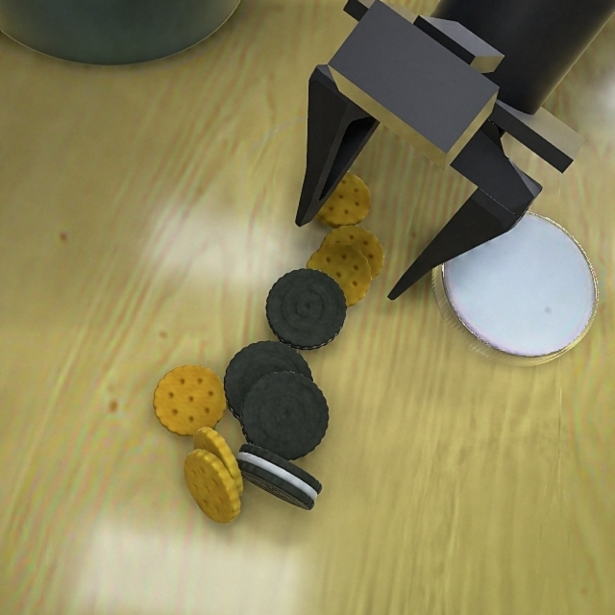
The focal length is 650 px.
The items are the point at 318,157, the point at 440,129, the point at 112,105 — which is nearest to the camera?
the point at 440,129

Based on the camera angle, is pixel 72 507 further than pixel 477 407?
No

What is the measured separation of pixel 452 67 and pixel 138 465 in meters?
0.219

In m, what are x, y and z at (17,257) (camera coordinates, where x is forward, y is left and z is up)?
(0.325, 0.145, 0.025)

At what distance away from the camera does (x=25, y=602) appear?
0.274 metres

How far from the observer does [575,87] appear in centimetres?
40.7

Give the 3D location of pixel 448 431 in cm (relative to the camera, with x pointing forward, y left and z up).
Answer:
(32.2, -7.0, -6.2)

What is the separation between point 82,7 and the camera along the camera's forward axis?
1.058 ft

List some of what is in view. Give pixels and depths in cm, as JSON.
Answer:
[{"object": "black sandwich biscuit", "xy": [308, 305], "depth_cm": 31.9}, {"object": "yellow cracker", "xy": [197, 398], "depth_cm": 30.6}]

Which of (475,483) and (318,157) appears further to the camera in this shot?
(475,483)

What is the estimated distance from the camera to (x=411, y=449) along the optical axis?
0.316 meters

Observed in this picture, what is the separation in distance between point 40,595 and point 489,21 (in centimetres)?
28.9

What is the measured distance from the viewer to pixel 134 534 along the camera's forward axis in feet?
0.945

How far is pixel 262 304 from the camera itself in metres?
0.332

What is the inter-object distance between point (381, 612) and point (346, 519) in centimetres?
4.2

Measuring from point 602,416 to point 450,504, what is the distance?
0.096m

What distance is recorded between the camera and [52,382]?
306mm

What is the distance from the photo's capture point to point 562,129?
0.269 meters
